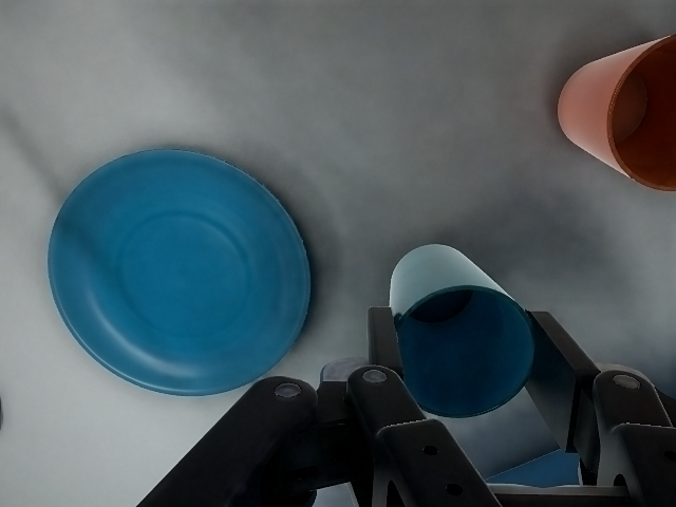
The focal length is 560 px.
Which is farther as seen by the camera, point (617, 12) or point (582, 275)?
point (582, 275)

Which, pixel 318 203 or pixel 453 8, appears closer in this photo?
pixel 453 8

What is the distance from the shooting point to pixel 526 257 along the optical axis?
214 millimetres

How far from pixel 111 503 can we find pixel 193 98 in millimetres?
185

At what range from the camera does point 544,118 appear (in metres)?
0.199

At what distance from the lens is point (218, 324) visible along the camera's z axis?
0.222m

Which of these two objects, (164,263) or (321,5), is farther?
(164,263)

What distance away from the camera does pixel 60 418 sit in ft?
0.791

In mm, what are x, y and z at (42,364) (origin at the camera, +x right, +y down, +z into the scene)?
(-124, 47, 233)

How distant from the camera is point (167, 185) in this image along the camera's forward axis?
205 millimetres

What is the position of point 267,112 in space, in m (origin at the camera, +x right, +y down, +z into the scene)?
(-0.025, -0.051, 0.201)

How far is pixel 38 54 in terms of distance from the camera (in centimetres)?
19.7

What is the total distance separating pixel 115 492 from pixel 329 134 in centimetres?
18.6

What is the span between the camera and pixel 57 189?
0.692ft

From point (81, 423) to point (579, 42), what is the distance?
0.247 metres

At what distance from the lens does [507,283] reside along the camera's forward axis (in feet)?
0.714

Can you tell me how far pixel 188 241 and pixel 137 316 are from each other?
3.9 cm
